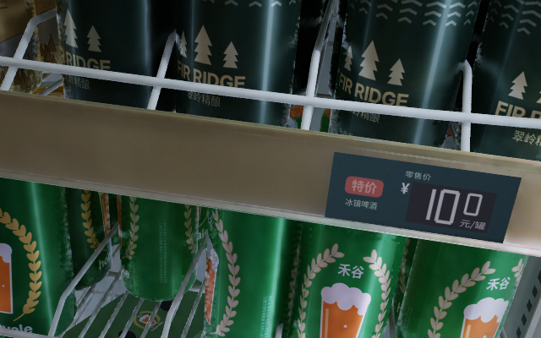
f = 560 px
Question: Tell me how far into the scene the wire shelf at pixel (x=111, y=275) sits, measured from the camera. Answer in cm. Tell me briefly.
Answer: Looks like 51.1 centimetres.

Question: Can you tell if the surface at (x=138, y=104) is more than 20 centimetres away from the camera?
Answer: Yes.

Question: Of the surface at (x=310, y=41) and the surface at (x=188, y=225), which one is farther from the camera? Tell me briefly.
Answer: The surface at (x=188, y=225), I'd say.

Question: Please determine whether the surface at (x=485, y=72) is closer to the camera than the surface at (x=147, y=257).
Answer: Yes.

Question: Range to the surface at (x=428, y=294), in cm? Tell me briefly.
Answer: Close to 35.3 centimetres.

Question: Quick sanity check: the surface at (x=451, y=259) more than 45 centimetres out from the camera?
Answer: No.

